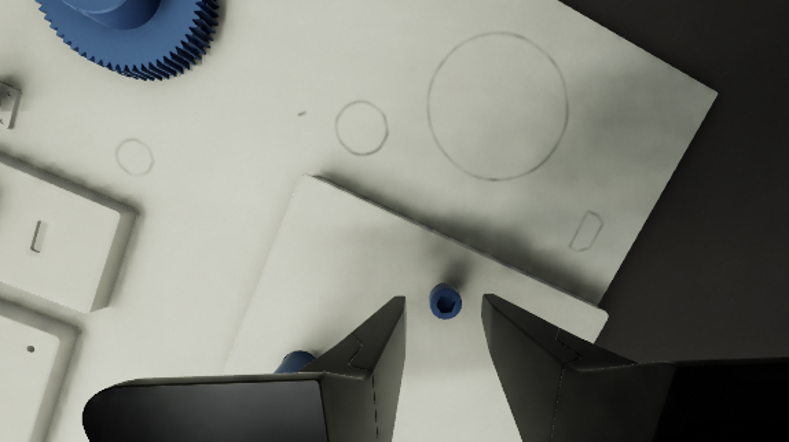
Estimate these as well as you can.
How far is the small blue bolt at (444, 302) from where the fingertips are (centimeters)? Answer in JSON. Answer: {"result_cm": 0.9}
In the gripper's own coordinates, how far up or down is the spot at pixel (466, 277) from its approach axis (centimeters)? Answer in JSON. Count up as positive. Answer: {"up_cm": 0.3}
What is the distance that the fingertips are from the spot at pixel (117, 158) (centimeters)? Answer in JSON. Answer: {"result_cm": 15.7}
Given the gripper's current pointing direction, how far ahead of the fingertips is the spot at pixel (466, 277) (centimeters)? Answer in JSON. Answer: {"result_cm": 2.0}
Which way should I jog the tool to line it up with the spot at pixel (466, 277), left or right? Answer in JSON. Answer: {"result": "right"}
